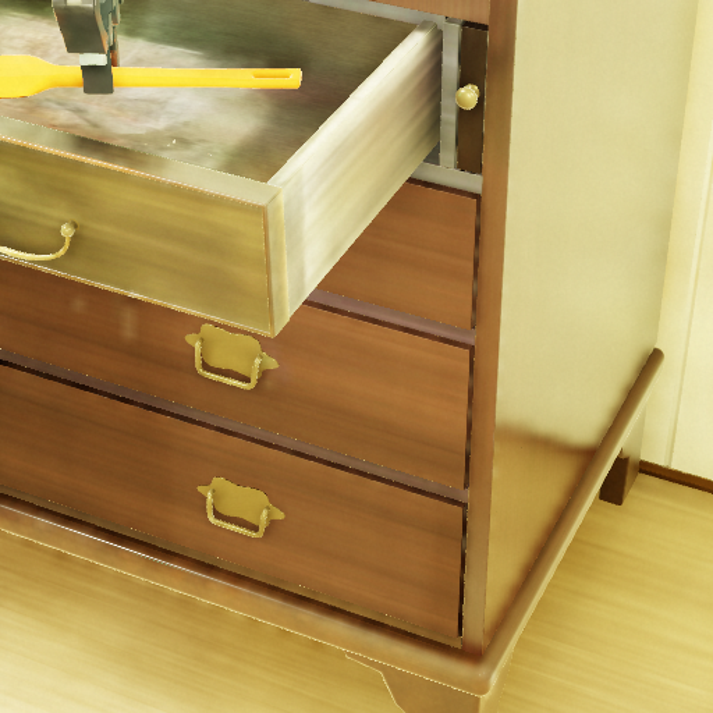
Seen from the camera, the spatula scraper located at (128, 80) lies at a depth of 4.0 ft.
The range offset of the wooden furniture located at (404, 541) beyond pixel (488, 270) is 0.7 ft.
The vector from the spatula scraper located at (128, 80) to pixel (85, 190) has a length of 0.5 ft.
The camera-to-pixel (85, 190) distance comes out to 3.6 ft.
